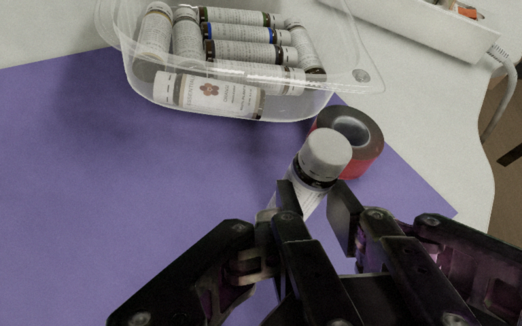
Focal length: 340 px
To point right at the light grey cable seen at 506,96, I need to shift 0.283 m to the right and 0.013 m up.
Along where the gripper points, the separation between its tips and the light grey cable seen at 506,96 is 0.241 m.
